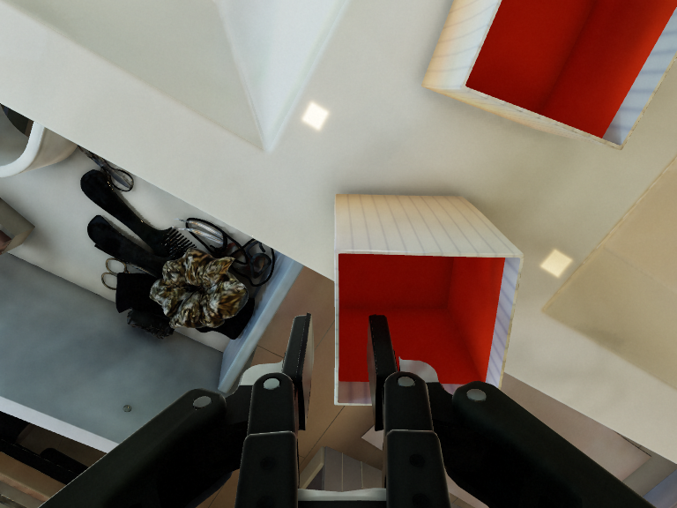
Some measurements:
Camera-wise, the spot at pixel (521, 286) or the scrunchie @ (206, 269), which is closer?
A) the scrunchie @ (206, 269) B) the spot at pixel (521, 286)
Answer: B) the spot at pixel (521, 286)
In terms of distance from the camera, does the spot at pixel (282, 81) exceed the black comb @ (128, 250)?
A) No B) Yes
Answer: A) No
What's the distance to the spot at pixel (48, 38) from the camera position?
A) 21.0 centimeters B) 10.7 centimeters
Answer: A) 21.0 centimeters
